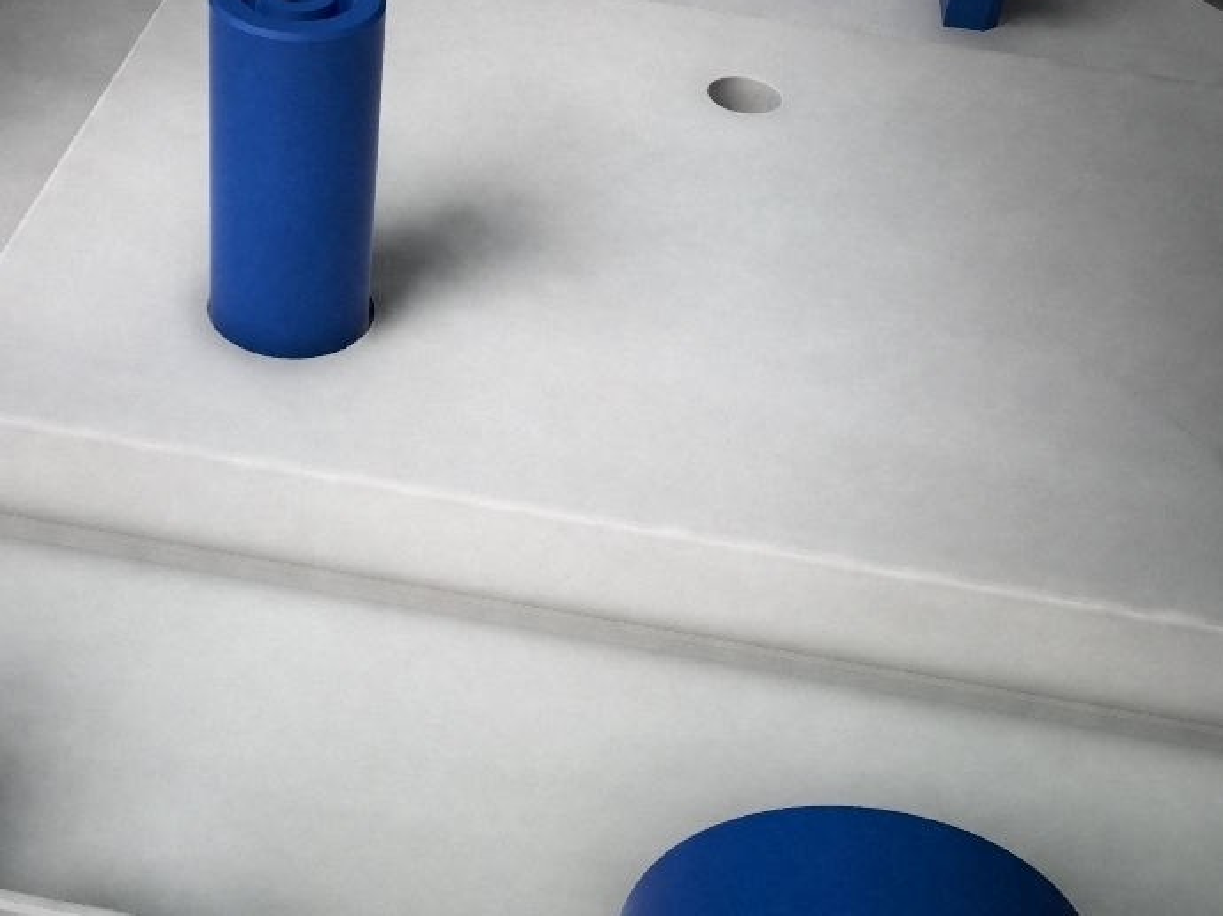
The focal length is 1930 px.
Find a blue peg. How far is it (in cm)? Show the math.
Position in the image: (289, 215)
Edge pixels: (209, 157), (377, 157)
Apparent span = 377 - 209 = 168 px
True span ≈ 1.6 cm
Depth = focal length · true span / apparent span = 1930 · 1.6 / 168 = 18.4 cm
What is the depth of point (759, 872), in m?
0.125
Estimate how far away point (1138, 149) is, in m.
0.236
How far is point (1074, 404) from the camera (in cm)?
19.5
